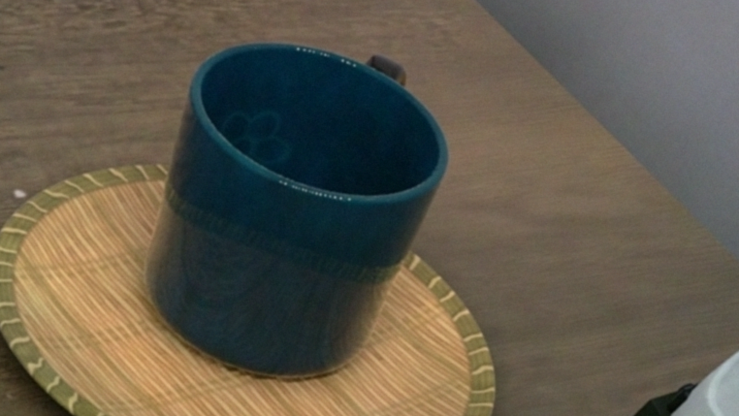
(1) Using depth, how far is the dark blue mug near (317, 205) from the spot at (558, 299)?
Solution: 18.4 cm
(2) How far apart are the spot at (679, 310) and the spot at (75, 121) in real space, point to point?
Solution: 24.6 cm
(3) Estimate depth: the dark blue mug near (317, 205).
Solution: 84.9 cm
(4) Tell me the distance between the spot at (18, 375) and the spot at (93, 125).
Solution: 16.4 cm
(5) How much distance lies between the spot at (462, 268) and the spot at (133, 274), point to point?
Solution: 14.2 cm
